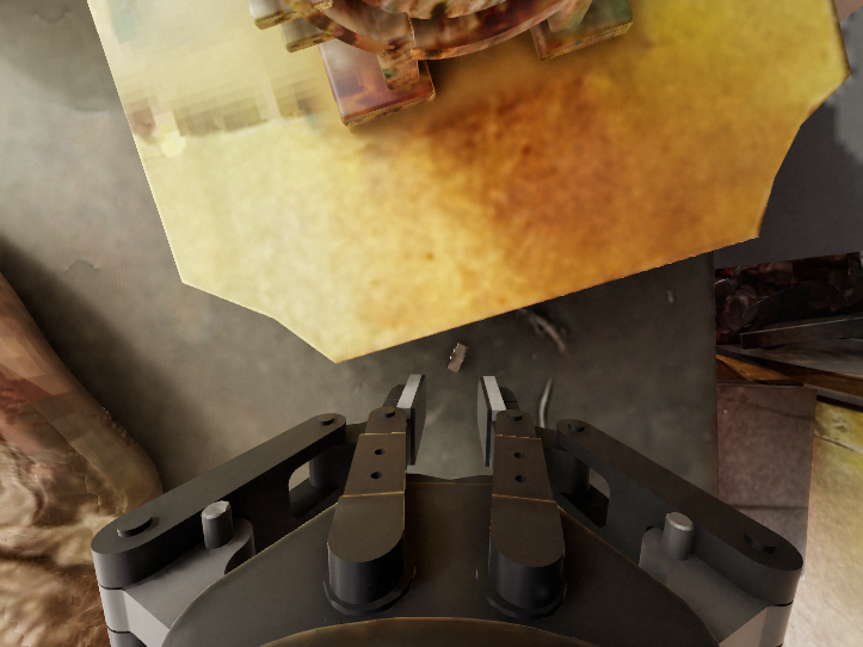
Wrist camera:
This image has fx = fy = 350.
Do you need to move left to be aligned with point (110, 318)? yes
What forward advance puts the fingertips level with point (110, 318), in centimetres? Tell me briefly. 3.5 cm more.
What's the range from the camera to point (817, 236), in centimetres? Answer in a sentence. The camera is 25.1 cm from point (817, 236).
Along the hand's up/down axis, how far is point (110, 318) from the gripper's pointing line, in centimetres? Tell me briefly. Estimate: 3.0 cm up.
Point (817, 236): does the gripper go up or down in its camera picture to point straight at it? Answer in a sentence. Move the hand up.
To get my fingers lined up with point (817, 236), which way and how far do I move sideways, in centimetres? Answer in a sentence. It comes to 25.8 cm to the right.
